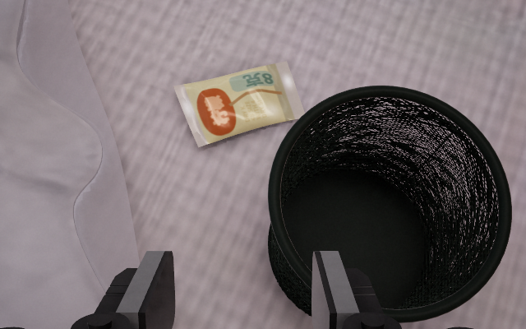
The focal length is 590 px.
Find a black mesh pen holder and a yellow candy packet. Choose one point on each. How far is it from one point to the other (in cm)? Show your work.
Black mesh pen holder: at (359, 228), depth ≈ 30.9 cm
Yellow candy packet: at (234, 98), depth ≈ 32.5 cm
Gap in the image plane ≈ 9.6 cm
Depth gap = 32.5 − 30.9 = 1.6 cm
Distance = √(gap in the image plane² + depth gap²) = √(9.6² + 1.6²) = 9.7 cm
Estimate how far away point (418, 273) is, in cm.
30.3
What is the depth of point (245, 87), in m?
0.328
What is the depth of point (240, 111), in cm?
32.3
